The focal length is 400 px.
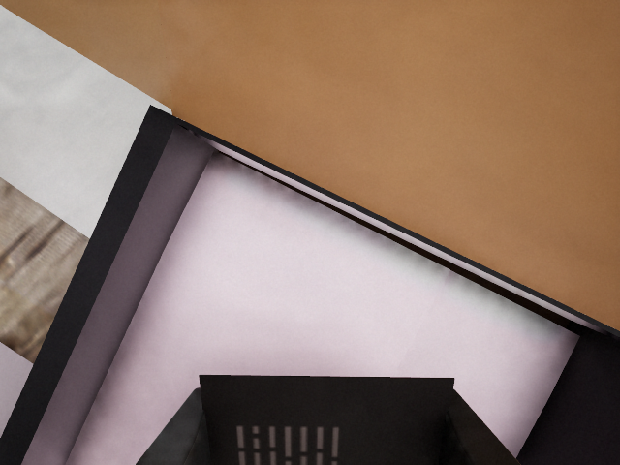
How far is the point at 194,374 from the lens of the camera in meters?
0.142

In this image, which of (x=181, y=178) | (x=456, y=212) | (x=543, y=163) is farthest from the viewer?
(x=181, y=178)

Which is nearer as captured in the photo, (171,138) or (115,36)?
(115,36)

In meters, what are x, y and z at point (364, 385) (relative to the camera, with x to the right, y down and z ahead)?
(0.012, 0.032, 0.086)

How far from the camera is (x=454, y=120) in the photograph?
0.069 meters

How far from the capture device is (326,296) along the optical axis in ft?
0.460

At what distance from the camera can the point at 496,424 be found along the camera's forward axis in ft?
0.475

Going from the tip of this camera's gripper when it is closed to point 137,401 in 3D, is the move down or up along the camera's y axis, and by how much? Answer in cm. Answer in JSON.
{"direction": "down", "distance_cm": 1.8}

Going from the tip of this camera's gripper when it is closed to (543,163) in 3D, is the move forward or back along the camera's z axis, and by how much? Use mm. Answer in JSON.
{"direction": "back", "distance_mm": 30}

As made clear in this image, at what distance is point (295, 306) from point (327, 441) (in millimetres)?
54

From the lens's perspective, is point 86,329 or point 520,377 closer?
point 86,329

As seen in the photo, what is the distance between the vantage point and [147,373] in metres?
0.142

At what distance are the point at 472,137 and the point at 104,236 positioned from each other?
89 mm

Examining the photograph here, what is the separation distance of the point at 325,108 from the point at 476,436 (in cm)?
7.2

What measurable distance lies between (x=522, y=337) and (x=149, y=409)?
135 millimetres

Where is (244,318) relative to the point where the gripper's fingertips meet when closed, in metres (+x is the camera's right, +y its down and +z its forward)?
(-0.025, -0.012, 0.041)

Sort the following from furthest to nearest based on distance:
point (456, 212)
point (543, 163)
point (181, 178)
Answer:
point (181, 178) > point (456, 212) > point (543, 163)

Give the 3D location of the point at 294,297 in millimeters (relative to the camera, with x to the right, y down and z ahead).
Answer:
(-5, 23, 140)

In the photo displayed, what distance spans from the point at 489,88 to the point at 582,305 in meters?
0.070

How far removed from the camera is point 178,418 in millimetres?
86

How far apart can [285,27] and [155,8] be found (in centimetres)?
2.6

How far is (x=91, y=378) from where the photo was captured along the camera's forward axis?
0.129 metres

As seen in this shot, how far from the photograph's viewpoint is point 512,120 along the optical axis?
0.064 meters

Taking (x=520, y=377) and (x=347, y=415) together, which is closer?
(x=347, y=415)

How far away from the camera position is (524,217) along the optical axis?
8.2 cm

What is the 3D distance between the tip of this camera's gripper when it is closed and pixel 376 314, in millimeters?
48

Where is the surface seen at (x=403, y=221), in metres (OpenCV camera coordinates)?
(0.023, -0.003, 0.101)
